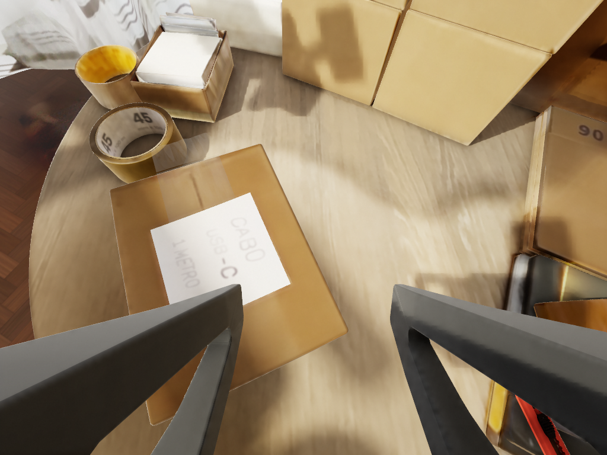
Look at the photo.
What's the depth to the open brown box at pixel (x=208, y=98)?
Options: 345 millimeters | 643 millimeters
345 millimeters
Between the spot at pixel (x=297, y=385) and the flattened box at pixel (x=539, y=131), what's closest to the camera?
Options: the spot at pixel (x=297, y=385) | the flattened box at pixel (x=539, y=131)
the spot at pixel (x=297, y=385)
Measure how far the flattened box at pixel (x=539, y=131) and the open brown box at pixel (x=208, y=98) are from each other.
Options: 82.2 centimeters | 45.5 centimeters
45.5 centimeters
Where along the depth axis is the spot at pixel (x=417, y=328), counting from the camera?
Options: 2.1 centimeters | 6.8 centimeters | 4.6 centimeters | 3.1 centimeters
6.8 centimeters
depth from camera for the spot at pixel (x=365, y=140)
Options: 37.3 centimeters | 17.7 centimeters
37.3 centimeters
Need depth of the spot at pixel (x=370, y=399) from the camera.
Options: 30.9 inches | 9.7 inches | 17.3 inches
9.7 inches
